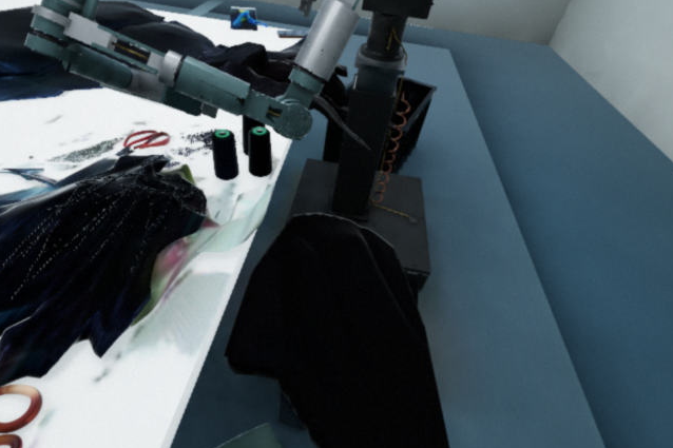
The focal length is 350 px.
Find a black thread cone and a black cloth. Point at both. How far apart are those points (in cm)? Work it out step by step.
Black thread cone: at (227, 171), depth ≈ 76.9 cm
Black cloth: at (329, 280), depth ≈ 91.3 cm
Offset in the image plane ≈ 36.7 cm
Depth offset = 91.3 - 76.9 = 14.4 cm
Total distance = sqrt(offset in the image plane^2 + depth offset^2) = sqrt(36.7^2 + 14.4^2) = 39.4 cm
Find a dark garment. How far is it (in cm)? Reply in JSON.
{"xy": [42, 88], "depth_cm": 101.1}
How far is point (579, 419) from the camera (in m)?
1.166
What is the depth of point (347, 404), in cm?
72.9
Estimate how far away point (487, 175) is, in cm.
218.3
